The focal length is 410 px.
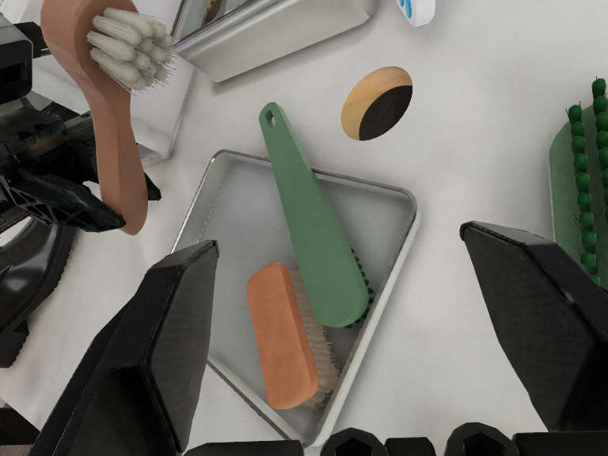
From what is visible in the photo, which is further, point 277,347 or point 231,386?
point 231,386

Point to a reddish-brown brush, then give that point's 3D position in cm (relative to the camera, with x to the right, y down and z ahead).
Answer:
(96, 41), at (-7.6, -6.8, 14.9)

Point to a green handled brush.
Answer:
[330, 297]

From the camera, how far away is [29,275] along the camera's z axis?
576 millimetres

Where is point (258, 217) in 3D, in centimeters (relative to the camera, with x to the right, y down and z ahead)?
(-3.8, -0.9, 33.6)

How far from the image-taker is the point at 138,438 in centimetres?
6.8

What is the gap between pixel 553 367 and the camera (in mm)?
72

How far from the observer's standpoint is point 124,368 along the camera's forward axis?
0.201 ft

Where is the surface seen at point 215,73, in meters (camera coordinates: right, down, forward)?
(-0.096, -0.168, 0.441)

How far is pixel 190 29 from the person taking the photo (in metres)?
0.434

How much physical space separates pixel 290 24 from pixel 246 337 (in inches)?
10.19

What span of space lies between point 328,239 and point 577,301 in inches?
7.31

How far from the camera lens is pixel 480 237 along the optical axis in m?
0.098

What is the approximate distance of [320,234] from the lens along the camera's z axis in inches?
10.03

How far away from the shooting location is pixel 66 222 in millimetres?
230

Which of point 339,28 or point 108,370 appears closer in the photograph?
point 108,370

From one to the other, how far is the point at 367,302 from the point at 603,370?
16.6 centimetres
